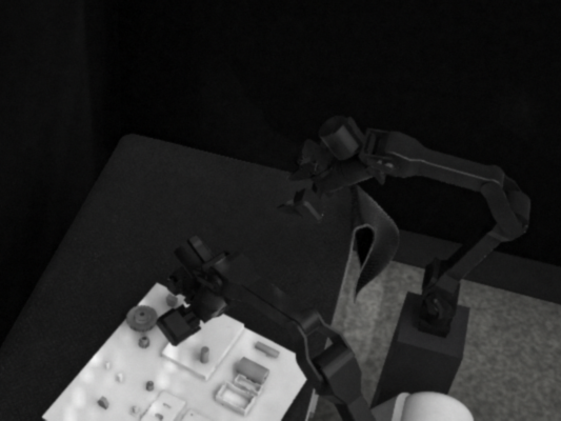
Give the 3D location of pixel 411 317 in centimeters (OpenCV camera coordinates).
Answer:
(28.0, 22.9, 200.8)

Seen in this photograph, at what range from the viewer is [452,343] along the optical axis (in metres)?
1.97

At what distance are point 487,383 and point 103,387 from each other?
1.45 meters

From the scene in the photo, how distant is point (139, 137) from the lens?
230.1 cm

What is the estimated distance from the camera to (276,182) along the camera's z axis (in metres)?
2.24

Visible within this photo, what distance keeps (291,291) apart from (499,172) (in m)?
0.56

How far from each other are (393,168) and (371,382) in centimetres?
129.9

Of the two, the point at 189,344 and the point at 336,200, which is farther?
the point at 336,200

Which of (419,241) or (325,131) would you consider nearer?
(325,131)

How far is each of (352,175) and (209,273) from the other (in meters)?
0.32

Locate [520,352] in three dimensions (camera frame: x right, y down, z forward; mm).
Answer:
(758, 447, 2956)

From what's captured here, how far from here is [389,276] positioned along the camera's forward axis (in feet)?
10.22

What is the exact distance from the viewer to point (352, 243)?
2.13 meters

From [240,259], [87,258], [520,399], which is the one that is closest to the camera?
[240,259]

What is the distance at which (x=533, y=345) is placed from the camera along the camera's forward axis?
2979 mm

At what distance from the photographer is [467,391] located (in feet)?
9.30

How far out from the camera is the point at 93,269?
2007mm
